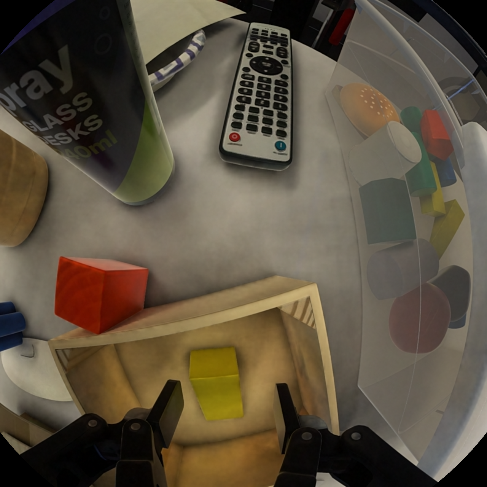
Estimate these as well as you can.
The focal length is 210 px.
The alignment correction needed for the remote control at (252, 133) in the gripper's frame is 0.015m right and 0.160m up.
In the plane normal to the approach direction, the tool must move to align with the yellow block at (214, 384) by 0.008m left and 0.001m up.
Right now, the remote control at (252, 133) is 0.163m from the gripper tips.
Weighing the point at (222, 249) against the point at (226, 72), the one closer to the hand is the point at (222, 249).
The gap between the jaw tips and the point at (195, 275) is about 0.077m.
